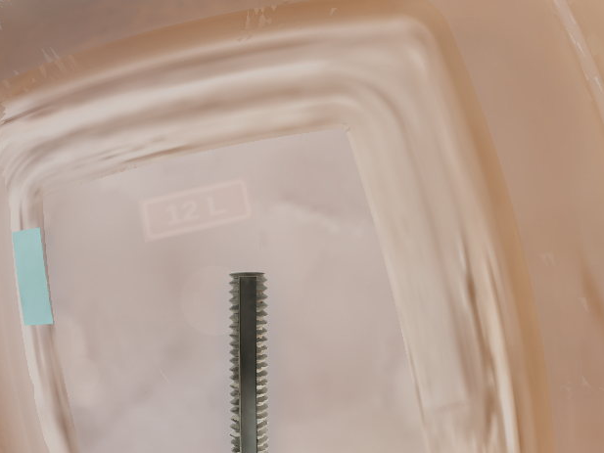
* **depth at pixel (252, 295):** 0.162 m
* **depth at pixel (257, 401):** 0.154 m
* **depth at pixel (261, 406):** 0.156 m
* **depth at pixel (233, 385):** 0.155 m
